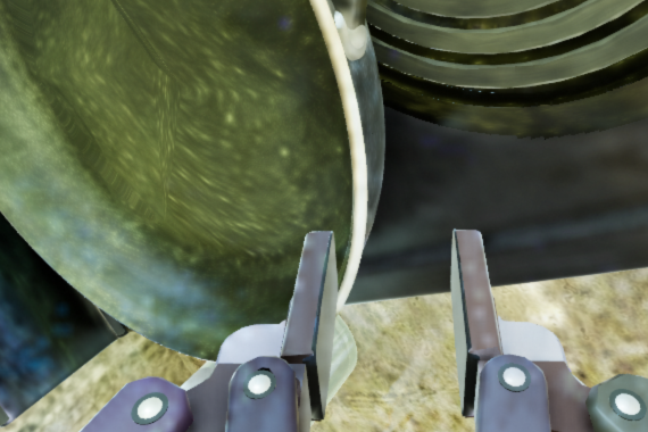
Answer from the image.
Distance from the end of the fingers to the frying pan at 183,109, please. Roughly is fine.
0.16 meters
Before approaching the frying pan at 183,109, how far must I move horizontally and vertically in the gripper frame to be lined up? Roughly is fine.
left 0.10 meters; down 0.02 meters
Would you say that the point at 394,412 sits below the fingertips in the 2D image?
yes
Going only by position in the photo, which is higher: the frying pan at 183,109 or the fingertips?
the frying pan at 183,109
